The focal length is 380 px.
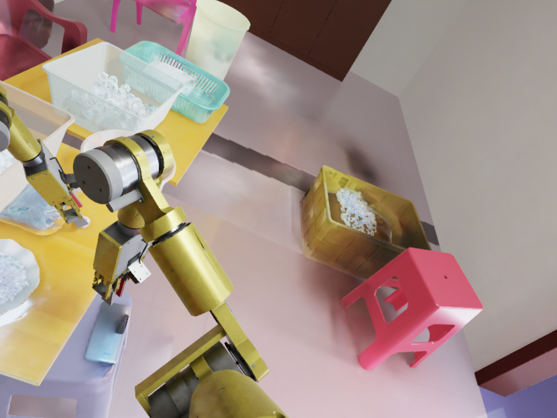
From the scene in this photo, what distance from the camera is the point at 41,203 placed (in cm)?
86.3

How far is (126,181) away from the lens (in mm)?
430

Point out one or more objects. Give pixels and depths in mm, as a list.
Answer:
- cream bin [210,44]: 2378 mm
- phone [106,335]: 912 mm
- turquoise basket [205,103]: 1538 mm
- red stool [429,282]: 1445 mm

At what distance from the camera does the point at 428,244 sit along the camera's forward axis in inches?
78.02

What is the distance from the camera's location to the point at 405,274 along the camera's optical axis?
4.984 ft

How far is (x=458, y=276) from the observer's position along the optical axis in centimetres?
155.9

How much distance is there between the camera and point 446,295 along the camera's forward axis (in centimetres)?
143.5

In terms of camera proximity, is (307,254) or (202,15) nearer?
(307,254)

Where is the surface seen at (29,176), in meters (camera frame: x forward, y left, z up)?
(0.677, 0.454, 0.059)

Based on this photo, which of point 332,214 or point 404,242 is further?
point 404,242

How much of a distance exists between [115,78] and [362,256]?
1.351 metres

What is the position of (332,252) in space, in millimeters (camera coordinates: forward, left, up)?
(1902, -275, -220)

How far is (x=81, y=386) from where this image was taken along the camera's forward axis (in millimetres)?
839

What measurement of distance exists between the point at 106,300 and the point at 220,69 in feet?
7.034

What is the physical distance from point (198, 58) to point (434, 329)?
2.101 m

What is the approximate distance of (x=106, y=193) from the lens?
420mm

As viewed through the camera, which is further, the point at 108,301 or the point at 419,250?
the point at 419,250

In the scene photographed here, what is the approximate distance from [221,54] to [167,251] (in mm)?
2264
